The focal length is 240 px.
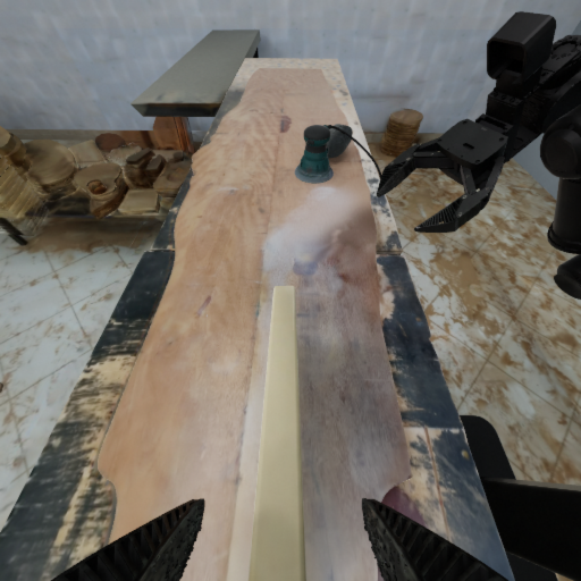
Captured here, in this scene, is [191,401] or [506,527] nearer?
[191,401]

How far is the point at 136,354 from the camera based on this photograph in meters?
0.459

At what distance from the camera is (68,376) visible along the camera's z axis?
1458 millimetres

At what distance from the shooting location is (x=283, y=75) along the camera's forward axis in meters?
1.369

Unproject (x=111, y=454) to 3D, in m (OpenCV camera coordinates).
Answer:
(-0.253, 0.232, 0.337)

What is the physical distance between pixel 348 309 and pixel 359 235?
0.221 meters

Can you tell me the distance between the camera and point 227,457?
0.334 meters

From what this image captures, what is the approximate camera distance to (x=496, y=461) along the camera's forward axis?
0.955 meters

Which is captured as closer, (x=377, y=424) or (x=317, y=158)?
(x=377, y=424)

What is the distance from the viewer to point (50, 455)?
36.7 centimetres

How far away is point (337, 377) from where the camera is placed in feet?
1.304

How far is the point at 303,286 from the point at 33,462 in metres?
1.751

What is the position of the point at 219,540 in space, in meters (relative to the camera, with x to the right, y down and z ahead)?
(-0.086, 0.302, 0.287)

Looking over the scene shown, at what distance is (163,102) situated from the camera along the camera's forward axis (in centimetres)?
123.1

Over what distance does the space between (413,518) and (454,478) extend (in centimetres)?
8.5

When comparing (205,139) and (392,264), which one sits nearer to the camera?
(392,264)

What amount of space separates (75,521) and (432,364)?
601 mm
